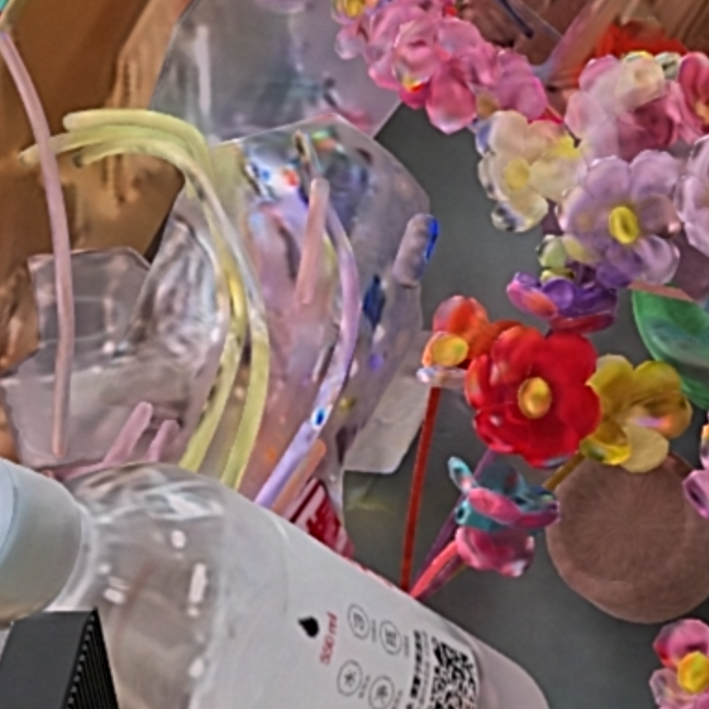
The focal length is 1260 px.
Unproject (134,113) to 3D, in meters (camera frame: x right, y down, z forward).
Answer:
(-0.075, -0.082, 0.435)

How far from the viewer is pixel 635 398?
1.029ft

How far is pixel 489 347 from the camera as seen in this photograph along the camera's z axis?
328 millimetres

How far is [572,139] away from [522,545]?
110 millimetres

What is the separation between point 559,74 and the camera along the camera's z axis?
384 millimetres

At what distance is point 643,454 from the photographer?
30.0cm

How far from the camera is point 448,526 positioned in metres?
0.37

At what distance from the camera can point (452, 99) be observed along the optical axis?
350 millimetres

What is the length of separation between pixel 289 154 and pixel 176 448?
0.335 ft

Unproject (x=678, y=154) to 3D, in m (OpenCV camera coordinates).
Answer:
(0.087, -0.053, 0.338)

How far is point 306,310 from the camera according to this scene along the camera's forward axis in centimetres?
39.9

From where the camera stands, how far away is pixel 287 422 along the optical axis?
39.7cm

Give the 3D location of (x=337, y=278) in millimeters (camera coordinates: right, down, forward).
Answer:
(-5, -24, 399)

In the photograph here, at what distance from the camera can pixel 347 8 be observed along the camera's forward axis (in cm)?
39.8
